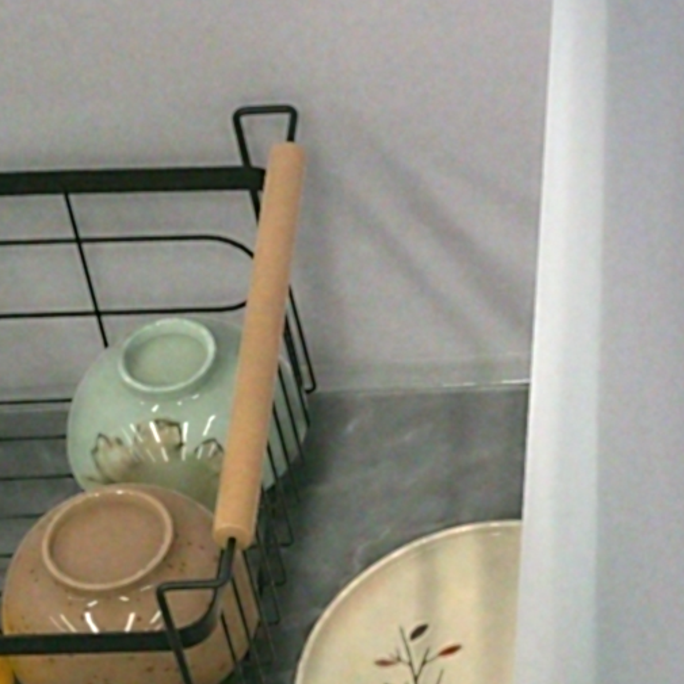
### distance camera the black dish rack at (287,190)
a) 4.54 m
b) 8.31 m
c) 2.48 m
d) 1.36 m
c

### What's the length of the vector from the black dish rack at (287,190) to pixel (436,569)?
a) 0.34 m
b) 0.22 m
b

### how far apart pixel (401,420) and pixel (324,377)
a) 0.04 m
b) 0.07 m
b

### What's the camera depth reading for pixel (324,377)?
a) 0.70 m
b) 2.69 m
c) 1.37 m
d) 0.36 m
b

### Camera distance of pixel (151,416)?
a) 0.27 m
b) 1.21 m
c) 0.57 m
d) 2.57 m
d

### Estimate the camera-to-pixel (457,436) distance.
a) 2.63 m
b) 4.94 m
a

